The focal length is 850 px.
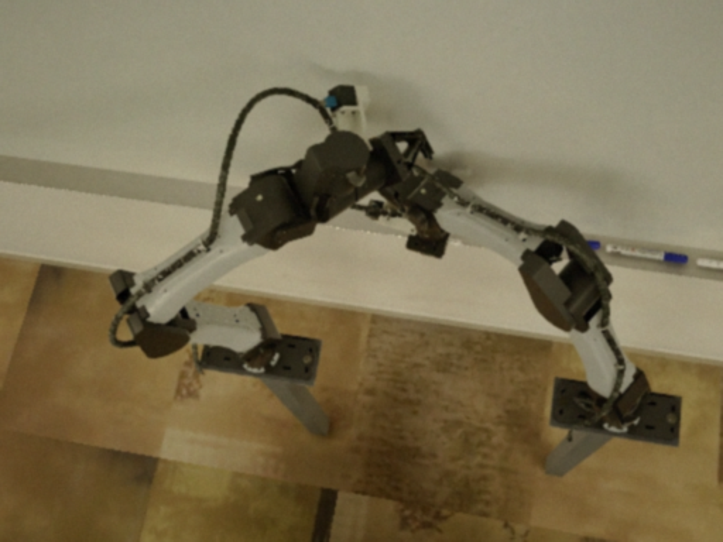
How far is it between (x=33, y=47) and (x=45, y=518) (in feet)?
4.818

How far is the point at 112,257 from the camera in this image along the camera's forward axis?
235.1 cm

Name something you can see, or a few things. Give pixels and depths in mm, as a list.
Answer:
- blue marker (650, 256): 1495 mm

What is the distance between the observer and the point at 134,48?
120.1 cm

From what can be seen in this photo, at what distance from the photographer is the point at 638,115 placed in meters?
1.127

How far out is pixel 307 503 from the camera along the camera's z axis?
2222 millimetres

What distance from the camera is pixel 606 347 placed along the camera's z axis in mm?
1195

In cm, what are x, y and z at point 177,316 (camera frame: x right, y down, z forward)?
(-25.0, 6.2, 114.8)

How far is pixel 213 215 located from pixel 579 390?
29.20 inches

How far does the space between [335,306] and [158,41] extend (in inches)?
51.13

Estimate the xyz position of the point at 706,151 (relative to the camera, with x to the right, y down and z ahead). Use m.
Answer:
(0.483, -0.167, 1.184)

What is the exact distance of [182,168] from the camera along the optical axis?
158.2 centimetres

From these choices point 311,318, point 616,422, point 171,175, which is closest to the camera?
point 616,422

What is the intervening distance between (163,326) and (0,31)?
1.677 ft

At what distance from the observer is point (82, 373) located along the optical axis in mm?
2393

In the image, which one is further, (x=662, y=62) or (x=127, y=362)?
(x=127, y=362)

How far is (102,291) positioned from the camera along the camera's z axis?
247.1 centimetres

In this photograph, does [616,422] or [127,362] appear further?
[127,362]
